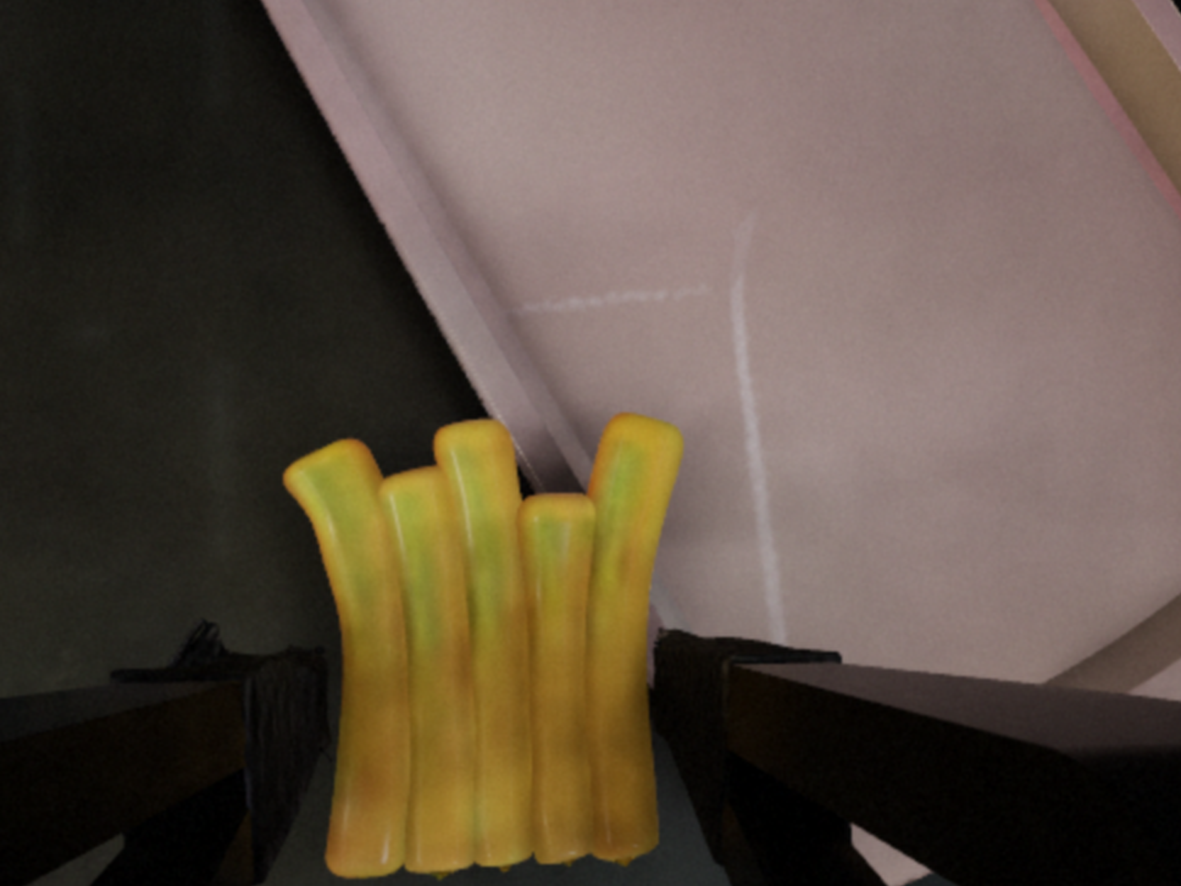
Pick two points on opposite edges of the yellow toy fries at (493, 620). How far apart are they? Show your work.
Real span ~ 5.6 cm
Opposite edges: (480, 420), (510, 863)
Span in pixels = sqrt((510 - 480)**2 + (863 - 420)**2) = 444 px
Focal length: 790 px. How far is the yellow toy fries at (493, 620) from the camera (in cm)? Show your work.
Distance from the camera = focal length * real span / span in pixels = 790 * 5.6 / 444 = 10.0 cm
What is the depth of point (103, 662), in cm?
14.0
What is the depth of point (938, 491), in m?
0.144
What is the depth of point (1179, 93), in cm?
14.6
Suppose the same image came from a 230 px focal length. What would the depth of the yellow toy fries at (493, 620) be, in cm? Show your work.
Distance from the camera = focal length * real span / span in pixels = 230 * 5.6 / 444 = 2.9 cm
